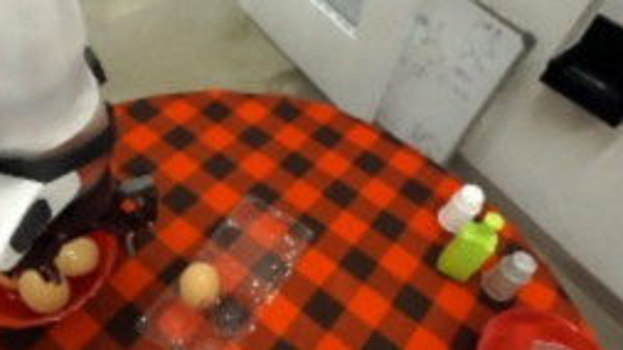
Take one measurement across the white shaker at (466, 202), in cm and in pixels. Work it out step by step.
Real span ≈ 7.7 cm
Opposite edges: (445, 228), (479, 187)
Span in pixels = √((479 - 445)² + (228 - 187)²) = 53 px
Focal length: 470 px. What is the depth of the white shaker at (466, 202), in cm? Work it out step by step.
Depth = focal length · real span / span in pixels = 470 · 7.7 / 53 = 68.3 cm
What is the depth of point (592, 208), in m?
1.330
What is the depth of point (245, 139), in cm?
73.2
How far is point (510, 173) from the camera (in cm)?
151.3
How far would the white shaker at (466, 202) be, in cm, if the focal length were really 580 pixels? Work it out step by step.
Depth = focal length · real span / span in pixels = 580 · 7.7 / 53 = 84.3 cm
